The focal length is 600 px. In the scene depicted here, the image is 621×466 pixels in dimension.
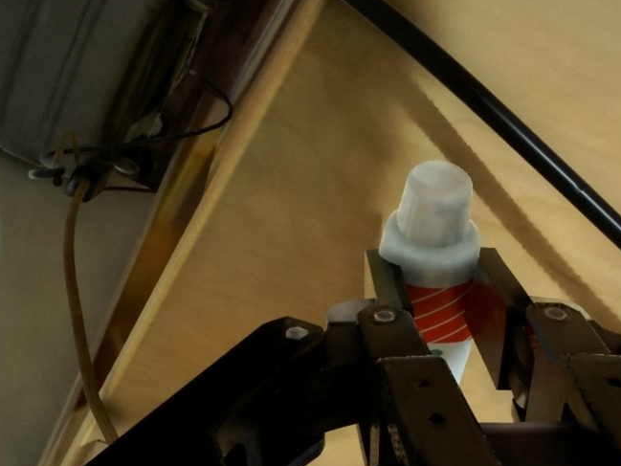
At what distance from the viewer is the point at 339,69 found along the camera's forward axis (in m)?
0.182

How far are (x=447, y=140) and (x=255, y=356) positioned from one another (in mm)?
114

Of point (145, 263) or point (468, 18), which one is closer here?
point (468, 18)

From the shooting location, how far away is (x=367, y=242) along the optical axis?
0.214 meters

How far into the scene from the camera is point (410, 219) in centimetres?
14.6

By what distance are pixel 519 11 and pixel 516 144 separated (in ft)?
0.139

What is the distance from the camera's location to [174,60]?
2.466 ft

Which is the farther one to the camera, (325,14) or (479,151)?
(479,151)

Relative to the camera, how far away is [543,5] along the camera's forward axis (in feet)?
0.573

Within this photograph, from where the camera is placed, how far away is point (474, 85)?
0.158m

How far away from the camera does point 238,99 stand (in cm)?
77.3

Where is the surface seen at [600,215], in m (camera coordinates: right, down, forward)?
(0.079, -0.005, 0.165)

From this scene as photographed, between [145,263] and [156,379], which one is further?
[145,263]

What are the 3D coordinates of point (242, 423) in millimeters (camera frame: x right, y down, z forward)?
(-11, 31, 98)

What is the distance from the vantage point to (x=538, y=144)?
16.1 centimetres

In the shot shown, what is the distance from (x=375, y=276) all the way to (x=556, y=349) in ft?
0.162

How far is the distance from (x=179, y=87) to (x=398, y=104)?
830 millimetres
